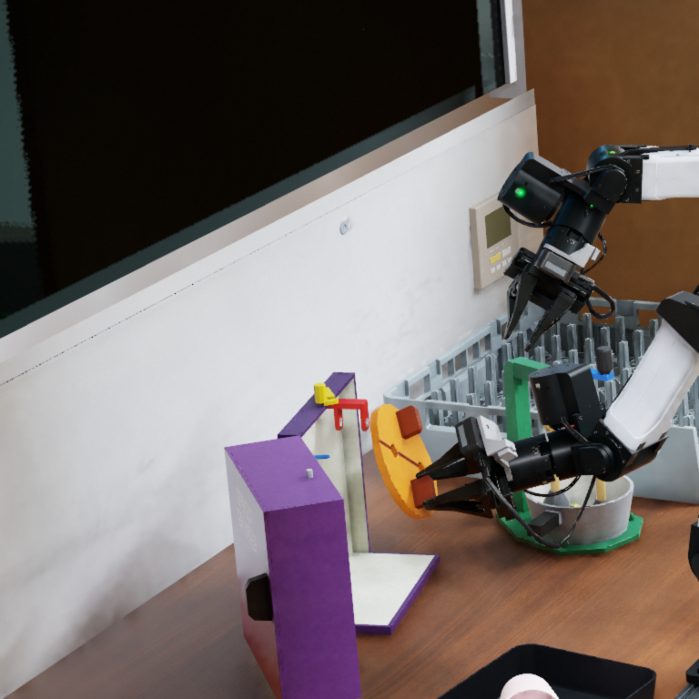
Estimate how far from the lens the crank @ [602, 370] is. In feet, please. 11.4 feet
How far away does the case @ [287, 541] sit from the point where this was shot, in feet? 10.1 feet
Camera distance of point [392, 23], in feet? 13.2 feet
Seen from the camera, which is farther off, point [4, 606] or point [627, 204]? point [627, 204]
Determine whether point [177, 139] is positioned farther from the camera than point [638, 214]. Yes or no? no
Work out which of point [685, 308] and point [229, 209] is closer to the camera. point [685, 308]
